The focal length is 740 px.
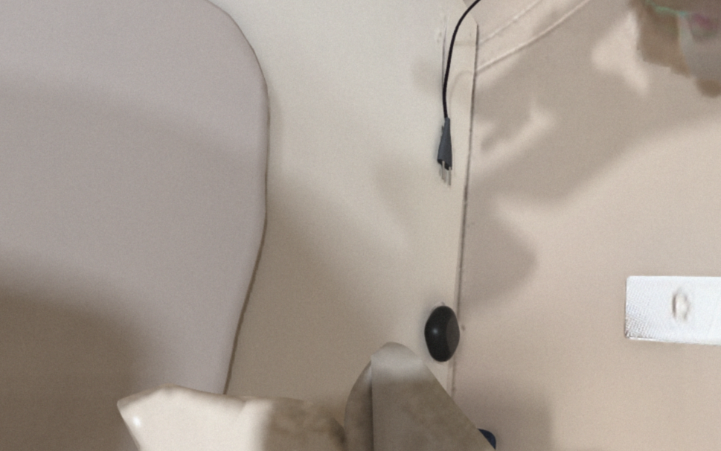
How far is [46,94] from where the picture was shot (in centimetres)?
37.1

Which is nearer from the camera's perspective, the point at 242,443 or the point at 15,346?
the point at 242,443

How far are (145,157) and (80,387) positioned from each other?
134 millimetres

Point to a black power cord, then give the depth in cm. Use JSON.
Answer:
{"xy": [445, 155], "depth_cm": 85.4}

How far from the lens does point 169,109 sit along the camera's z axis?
44.8 centimetres

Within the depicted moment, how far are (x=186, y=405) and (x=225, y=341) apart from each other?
0.691ft

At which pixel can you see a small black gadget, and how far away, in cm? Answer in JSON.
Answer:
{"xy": [443, 318], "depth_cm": 78.9}

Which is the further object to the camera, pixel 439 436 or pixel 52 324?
pixel 52 324

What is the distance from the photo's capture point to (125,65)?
1.374 feet

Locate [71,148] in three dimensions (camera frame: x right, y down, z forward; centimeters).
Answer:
(-15.0, -4.0, 38.3)

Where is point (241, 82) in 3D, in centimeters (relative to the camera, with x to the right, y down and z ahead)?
(-8.3, -9.9, 51.3)

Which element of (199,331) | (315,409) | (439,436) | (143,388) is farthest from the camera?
(199,331)

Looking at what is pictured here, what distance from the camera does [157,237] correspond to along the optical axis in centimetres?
43.3

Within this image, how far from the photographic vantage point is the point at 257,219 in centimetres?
52.0

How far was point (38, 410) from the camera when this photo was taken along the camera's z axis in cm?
35.6

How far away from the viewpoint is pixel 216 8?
0.49 meters

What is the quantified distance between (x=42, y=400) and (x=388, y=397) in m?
0.21

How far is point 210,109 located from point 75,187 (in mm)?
124

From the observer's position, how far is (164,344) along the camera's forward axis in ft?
1.42
